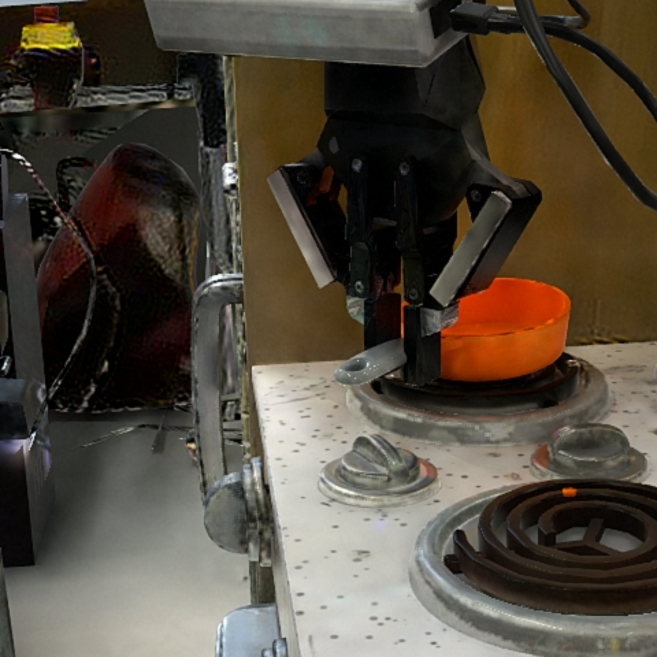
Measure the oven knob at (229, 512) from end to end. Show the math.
Actual size: about 4.1 cm
Edges: (227, 475), (232, 552)
Apparent size = sqrt((232 - 227)^2 + (552 - 475)^2) = 77 px
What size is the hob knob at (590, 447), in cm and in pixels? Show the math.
Actual size: about 3.7 cm
Edges: (547, 447), (629, 447)
Apparent size = 629 - 547 = 82 px
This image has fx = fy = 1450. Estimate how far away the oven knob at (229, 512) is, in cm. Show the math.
Distance from the camera = focal length * actual size / apparent size = 1450 * 4.1 / 77 = 77.2 cm
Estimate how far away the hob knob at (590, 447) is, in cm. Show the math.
Distance from the camera = focal length * actual size / apparent size = 1450 * 3.7 / 82 = 65.4 cm
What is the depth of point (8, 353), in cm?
177.0
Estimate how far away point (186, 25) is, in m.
0.584
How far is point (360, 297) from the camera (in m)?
0.672
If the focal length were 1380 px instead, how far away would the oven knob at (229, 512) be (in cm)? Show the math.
Distance from the camera = focal length * actual size / apparent size = 1380 * 4.1 / 77 = 73.5 cm
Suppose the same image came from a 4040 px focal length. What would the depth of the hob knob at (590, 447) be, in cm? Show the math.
Distance from the camera = focal length * actual size / apparent size = 4040 * 3.7 / 82 = 182.3 cm
